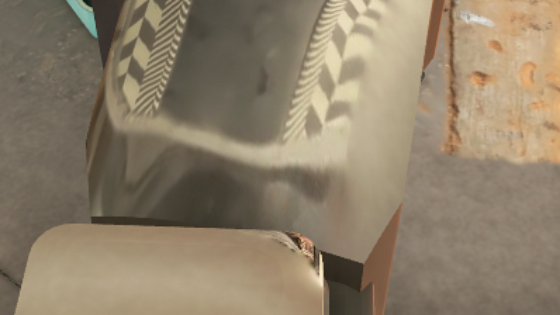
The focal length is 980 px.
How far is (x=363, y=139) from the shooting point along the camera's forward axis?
723 millimetres

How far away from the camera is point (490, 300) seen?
175.1 cm

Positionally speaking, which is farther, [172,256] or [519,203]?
[519,203]

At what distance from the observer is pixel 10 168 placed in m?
1.934

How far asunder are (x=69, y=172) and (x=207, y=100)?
1254 millimetres

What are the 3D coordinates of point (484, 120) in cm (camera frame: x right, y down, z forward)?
(41.8, -7.7, 202.6)

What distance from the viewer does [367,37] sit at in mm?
760

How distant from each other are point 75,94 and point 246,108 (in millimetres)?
1403

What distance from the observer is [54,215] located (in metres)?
1.859

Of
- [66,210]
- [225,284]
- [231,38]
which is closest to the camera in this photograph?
[225,284]

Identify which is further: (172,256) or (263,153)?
(263,153)

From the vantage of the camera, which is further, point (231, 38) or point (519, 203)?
point (519, 203)

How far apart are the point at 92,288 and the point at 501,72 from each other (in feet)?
5.428

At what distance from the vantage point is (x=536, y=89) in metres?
2.083

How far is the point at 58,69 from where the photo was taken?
6.933 ft

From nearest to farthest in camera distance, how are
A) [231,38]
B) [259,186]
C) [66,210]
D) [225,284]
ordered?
[225,284] < [259,186] < [231,38] < [66,210]

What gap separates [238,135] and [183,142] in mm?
41

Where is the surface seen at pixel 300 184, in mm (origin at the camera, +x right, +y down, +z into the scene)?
(15, 20, 706)

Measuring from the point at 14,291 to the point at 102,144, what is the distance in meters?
1.106

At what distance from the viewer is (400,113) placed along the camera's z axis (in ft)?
2.430

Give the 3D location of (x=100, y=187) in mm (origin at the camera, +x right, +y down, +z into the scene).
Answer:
(-133, 22, 719)

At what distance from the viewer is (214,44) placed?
75.2 centimetres

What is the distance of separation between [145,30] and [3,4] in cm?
160.0
